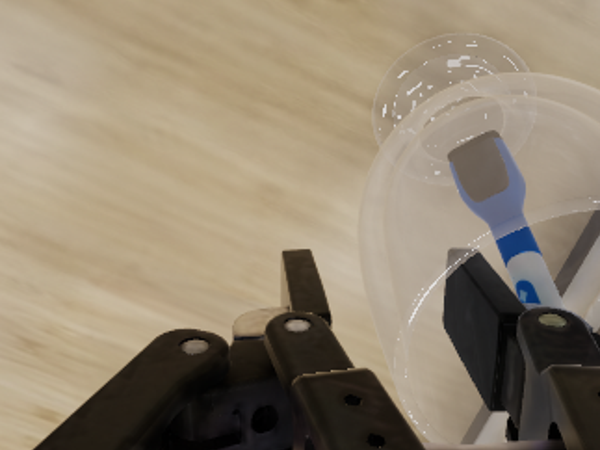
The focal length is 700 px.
Input: Estimate, in the real 3D scene, the distance from the point at (x=223, y=369) to the point at (x=186, y=145). [centimetres]
Output: 17.0
Input: Taking depth into account, what's the distance between the point at (x=318, y=413) and the point at (x=114, y=192)? [centimetres]
Output: 21.1
Input: What's farther from the viewpoint: the point at (x=309, y=304) or the point at (x=223, y=369)?
Output: point at (x=309, y=304)
Input: What is the distance between the camera and the point at (x=114, y=192)? [centimetres]
Output: 28.6
